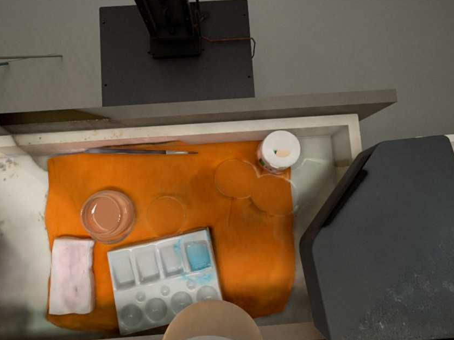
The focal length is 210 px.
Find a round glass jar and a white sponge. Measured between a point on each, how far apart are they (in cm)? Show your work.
Round glass jar: pixel (113, 216), depth ≈ 35.3 cm
White sponge: pixel (69, 254), depth ≈ 34.6 cm
Difference across the image ≈ 9.1 cm
Depth difference = 35.3 − 34.6 = 0.7 cm
Distance = √(difference across the image² + depth difference²) = √(9.1² + 0.7²) = 9.1 cm
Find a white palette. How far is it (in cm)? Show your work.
Location: (186, 280)
Edge pixels: (113, 292), (216, 268)
Size in pixels = √((216 − 113)² + (292 − 268)²) = 106 px
True size ≈ 16.6 cm
Distance = focal length × true size ÷ size in pixels = 210 × 16.6 ÷ 106 = 32.9 cm
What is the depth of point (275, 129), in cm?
32.9
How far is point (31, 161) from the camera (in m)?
0.369
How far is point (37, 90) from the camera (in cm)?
111.7
